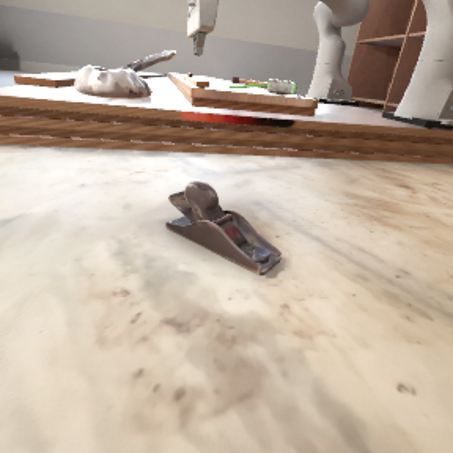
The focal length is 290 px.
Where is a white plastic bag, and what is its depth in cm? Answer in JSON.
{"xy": [88, 81], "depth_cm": 59.6}
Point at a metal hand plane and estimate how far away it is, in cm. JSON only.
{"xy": [217, 228], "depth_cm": 28.3}
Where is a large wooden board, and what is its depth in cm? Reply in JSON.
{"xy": [276, 99], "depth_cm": 67.4}
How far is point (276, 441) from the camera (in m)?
0.148
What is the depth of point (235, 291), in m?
0.248
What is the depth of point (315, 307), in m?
0.240
